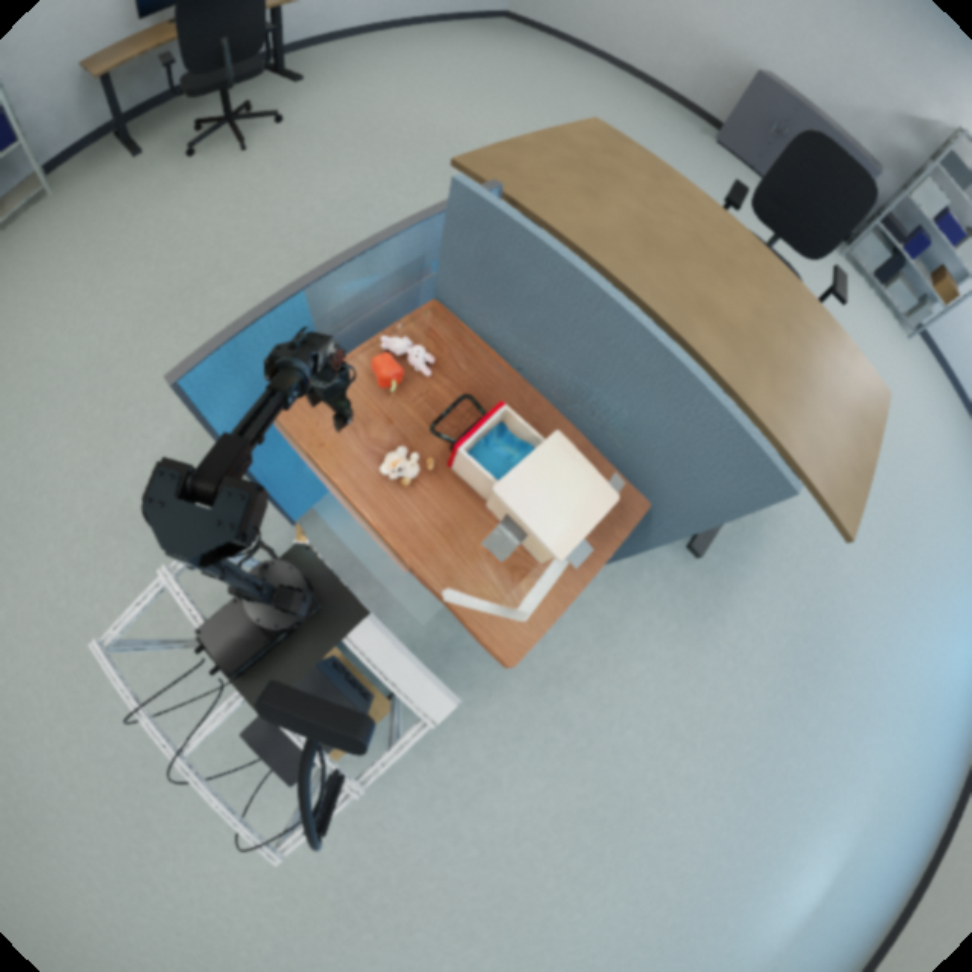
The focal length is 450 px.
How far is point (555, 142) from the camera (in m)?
1.151
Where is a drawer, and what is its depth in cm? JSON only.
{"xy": [460, 451], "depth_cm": 69.1}
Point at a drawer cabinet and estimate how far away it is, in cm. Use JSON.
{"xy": [568, 498], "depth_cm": 68.3}
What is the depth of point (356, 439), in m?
0.755
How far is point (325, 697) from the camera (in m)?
0.834
